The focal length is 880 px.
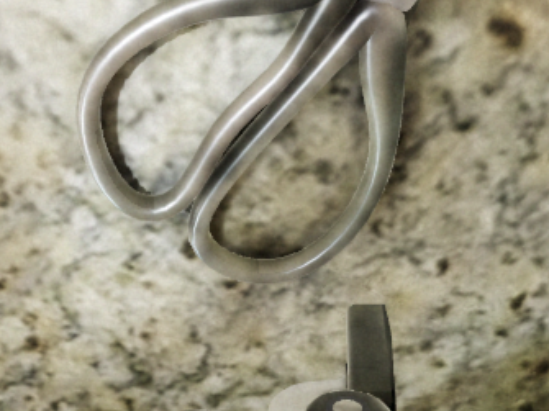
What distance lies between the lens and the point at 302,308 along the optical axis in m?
0.292

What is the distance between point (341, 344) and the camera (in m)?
0.301

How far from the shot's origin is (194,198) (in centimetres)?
25.9

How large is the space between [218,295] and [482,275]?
88 millimetres

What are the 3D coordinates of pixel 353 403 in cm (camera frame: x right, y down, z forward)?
(1.1, 2.7, 11.7)

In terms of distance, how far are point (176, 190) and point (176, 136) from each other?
0.051 ft

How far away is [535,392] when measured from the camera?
0.319 meters

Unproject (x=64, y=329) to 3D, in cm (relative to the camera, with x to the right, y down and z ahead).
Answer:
(-6.9, 4.1, 29.0)

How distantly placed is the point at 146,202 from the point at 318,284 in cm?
6.4

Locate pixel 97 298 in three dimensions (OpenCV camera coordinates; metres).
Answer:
(-0.057, 0.030, 0.285)

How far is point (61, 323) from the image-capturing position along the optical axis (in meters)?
0.289

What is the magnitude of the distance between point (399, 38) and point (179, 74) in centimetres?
6.1

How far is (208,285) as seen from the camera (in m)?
0.285

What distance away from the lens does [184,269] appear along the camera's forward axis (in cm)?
28.1

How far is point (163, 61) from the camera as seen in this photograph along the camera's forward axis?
0.806 feet

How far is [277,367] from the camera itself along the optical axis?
304 mm

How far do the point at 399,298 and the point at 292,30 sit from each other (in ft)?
0.328
